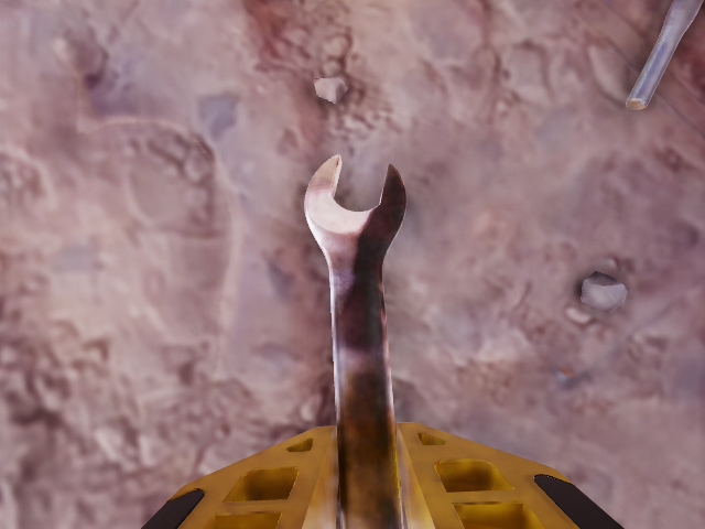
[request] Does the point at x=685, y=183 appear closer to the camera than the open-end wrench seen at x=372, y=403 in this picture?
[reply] No.
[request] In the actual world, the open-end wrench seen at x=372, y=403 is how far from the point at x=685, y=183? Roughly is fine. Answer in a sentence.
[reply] The point at x=685, y=183 lies at a distance from the open-end wrench seen at x=372, y=403 of about 5 inches.
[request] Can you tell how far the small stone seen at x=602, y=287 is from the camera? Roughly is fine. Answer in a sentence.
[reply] The depth of the small stone seen at x=602, y=287 is 4 inches.
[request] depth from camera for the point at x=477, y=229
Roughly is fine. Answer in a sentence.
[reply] Looking through the camera, the point at x=477, y=229 is about 4 inches away.
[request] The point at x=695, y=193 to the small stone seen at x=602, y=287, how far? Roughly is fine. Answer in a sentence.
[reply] A string stretched from the point at x=695, y=193 to the small stone seen at x=602, y=287 would measure 2 inches.
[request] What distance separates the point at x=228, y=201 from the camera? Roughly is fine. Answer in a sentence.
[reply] The distance between the lens and the point at x=228, y=201 is 5 inches.
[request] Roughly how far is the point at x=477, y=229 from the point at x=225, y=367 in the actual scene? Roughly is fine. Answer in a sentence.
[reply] Between the point at x=477, y=229 and the point at x=225, y=367, the distance is 4 inches.
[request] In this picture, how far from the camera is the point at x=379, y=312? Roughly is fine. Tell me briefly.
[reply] The camera depth at the point at x=379, y=312 is 4 inches.
